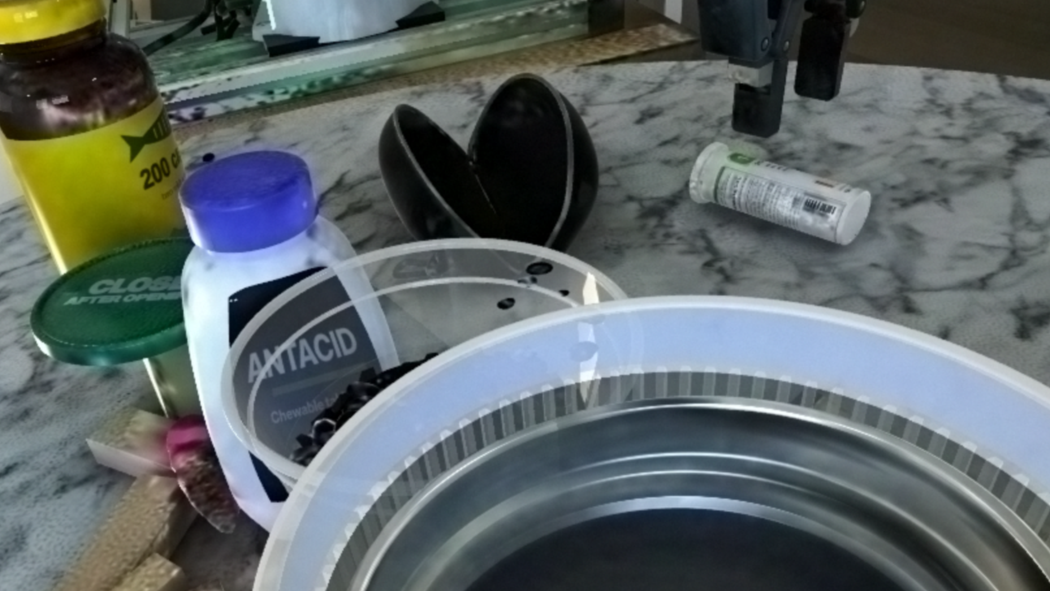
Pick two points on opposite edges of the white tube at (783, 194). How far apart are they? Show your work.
True size ≈ 8.4 cm
Opposite edges: (706, 169), (864, 221)
Apparent size = √((864 − 706)² + (221 − 169)²) = 166 px
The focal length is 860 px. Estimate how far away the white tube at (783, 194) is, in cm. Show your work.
Depth = focal length × true size ÷ apparent size = 860 × 8.4 ÷ 166 = 43.5 cm
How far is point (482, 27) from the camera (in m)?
0.80
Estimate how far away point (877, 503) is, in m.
0.14
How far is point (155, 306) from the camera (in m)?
0.34
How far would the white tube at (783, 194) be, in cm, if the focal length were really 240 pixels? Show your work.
Depth = focal length × true size ÷ apparent size = 240 × 8.4 ÷ 166 = 12.1 cm
